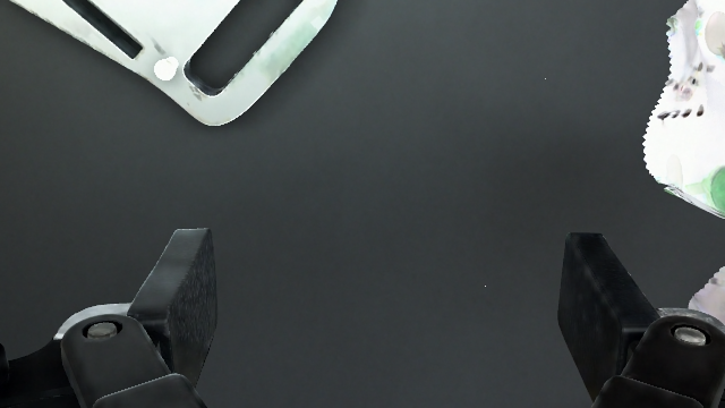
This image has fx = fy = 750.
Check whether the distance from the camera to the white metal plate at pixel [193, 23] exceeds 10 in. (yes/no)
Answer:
yes
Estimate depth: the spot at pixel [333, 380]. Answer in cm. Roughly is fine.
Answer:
The depth is 58 cm.
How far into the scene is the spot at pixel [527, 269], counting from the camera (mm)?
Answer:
Depth: 553 mm.
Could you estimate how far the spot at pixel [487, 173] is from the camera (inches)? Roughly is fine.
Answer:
Approximately 21 in.
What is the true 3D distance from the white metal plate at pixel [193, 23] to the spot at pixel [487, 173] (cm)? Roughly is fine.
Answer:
About 22 cm.
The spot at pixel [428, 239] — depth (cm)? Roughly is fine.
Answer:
That's 54 cm.
